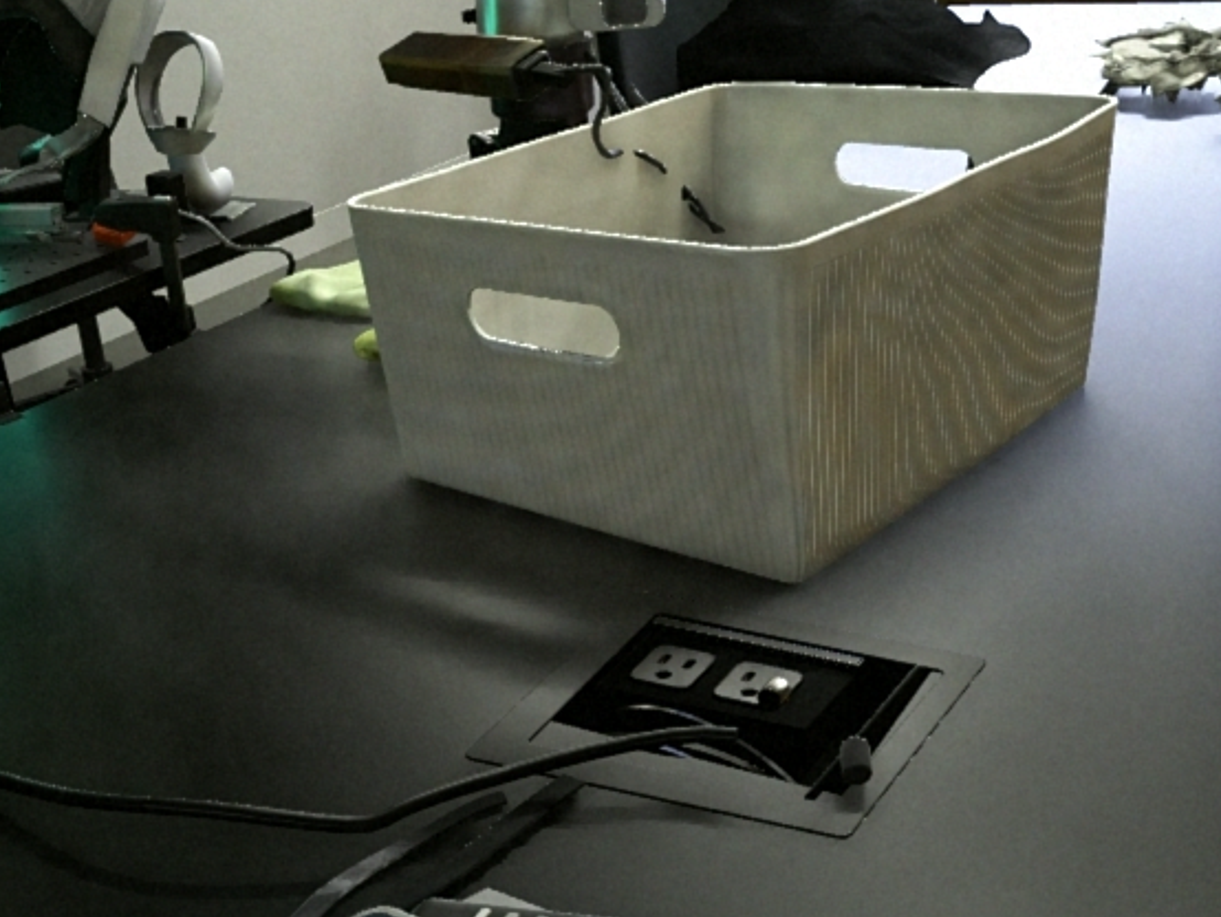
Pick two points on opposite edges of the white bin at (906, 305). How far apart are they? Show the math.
Physical size ≈ 43.6 cm
Edge pixels: (372, 320), (1090, 340)
Size in the image = √((1090 - 372)² + (340 - 320)²) = 718 px
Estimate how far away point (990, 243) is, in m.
0.828
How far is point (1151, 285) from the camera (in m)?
1.153
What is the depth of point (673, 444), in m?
0.775
